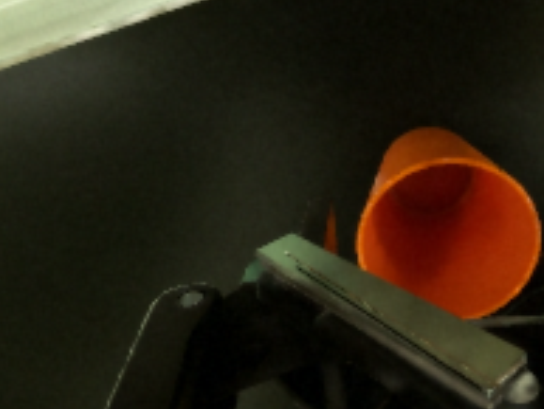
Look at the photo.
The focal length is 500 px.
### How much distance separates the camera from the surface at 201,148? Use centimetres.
29.9

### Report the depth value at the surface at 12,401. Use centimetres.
40.2

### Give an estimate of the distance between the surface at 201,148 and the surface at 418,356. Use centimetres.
23.7

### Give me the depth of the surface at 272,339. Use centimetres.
11.4

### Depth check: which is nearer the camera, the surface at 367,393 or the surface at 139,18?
surface at 367,393

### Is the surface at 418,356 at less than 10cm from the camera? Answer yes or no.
yes

